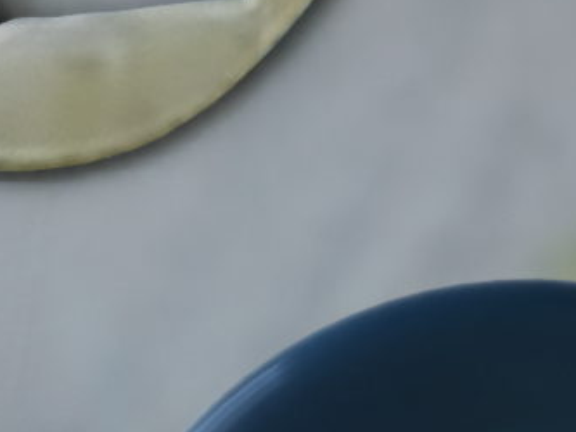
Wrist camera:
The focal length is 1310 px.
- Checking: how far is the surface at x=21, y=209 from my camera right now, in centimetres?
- It's roughly 41.0 centimetres from the lens.
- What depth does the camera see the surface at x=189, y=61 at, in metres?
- Depth: 0.413 metres.
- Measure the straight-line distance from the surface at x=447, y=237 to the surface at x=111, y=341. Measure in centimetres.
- Looks like 10.6 centimetres.
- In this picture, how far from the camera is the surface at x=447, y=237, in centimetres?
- About 39.7 centimetres from the camera.
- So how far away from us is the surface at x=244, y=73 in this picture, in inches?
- Depth: 16.3 inches.
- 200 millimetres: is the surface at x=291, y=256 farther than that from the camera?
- Yes
